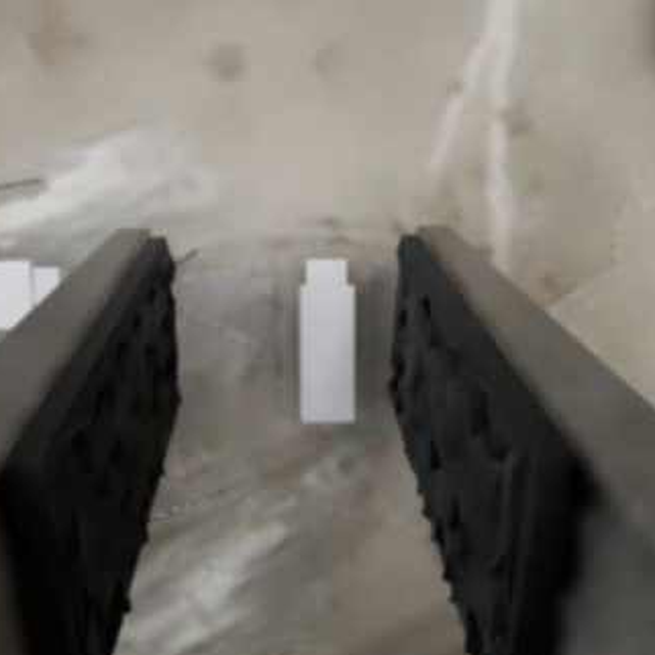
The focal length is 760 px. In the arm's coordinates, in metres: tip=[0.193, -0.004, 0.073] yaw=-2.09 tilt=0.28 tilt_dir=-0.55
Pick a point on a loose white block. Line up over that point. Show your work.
Loose white block: at (323, 288)
Going straight down, the gripper lands at: (283, 313)
Error right in the image ~ 0.006 m
Error up in the image ~ 0.004 m
Image right, in the arm's axes = (cos(yaw), sin(yaw)) = (cos(-2.09), sin(-2.09)) = (-0.496, -0.868)
Image up, in the arm's axes = (-sin(yaw), cos(yaw)) = (0.868, -0.496)
Move = error right * image right + error up * image up = 0.006 * (-0.496, -0.868) + 0.004 * (0.868, -0.496) = (0.000, -0.007) m
New position = tip + move = (0.193, -0.004) + (0.000, -0.007) = (0.193, -0.011) m
Distance to move = sqrt(0.000**2 + (-0.007)**2) = 0.007 m
Lined up before the move (within 0.02 m)? 0.007 < 0.02, so yes
